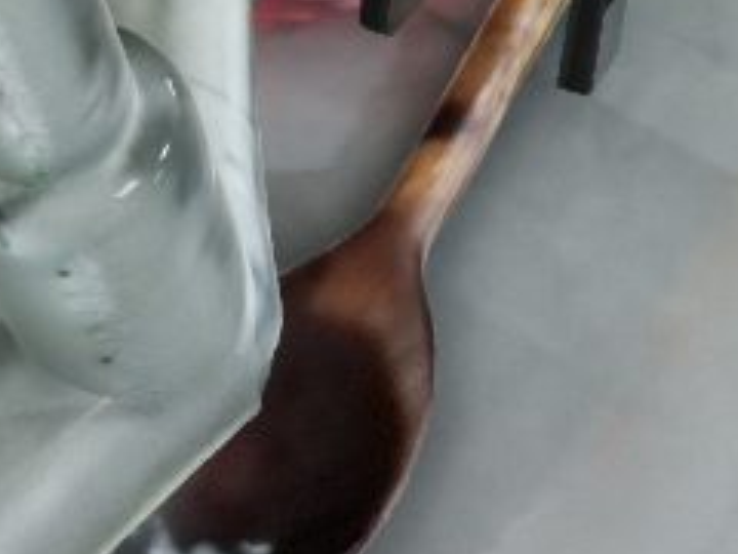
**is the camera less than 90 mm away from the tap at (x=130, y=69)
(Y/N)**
N

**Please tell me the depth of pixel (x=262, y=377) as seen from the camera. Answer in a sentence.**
I'd estimate 187 mm.

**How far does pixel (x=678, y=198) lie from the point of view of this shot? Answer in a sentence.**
The camera is 368 mm from pixel (x=678, y=198).

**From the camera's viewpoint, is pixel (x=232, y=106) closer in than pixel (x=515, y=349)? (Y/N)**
Y

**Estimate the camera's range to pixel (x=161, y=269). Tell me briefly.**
Around 158 mm.

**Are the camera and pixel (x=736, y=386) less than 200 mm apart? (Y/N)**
N

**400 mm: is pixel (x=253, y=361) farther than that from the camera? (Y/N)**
N

